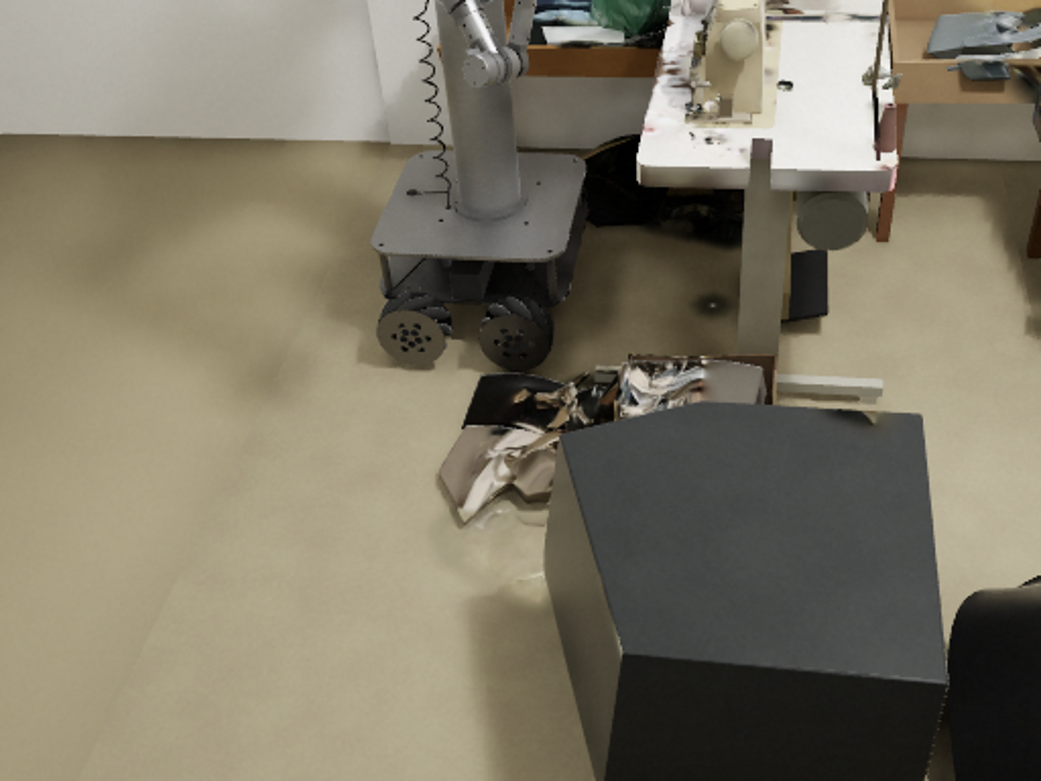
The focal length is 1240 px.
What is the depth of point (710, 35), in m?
2.434
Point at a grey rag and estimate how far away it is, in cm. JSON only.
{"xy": [952, 45], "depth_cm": 317.6}
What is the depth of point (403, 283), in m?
3.161
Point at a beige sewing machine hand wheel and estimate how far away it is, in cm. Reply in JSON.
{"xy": [741, 47], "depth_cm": 238.8}
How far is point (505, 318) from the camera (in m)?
2.980
